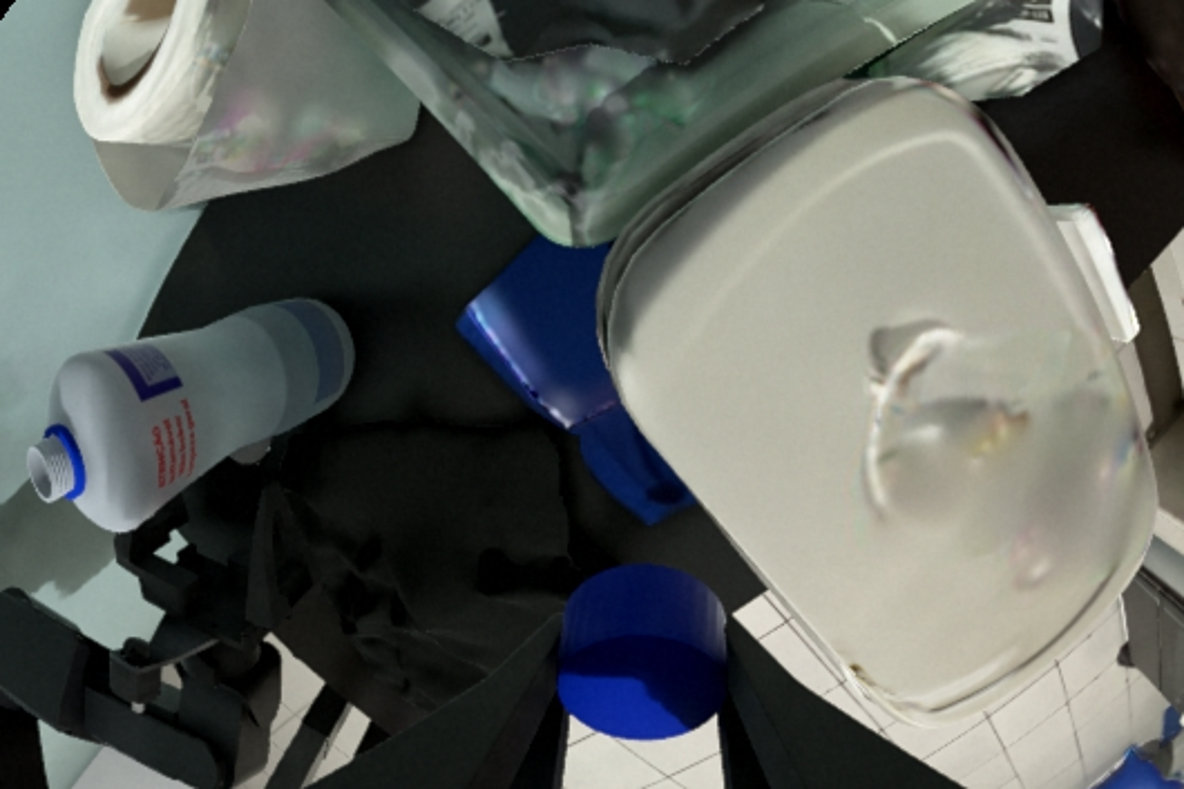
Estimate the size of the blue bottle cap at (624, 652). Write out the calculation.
Physical size ≈ 2.9 cm
Edge pixels: (559, 652), (725, 652)
Size in pixels = 725 - 559 = 166 px
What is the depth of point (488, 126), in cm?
17.3
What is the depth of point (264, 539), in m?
0.242
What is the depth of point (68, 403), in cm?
12.6
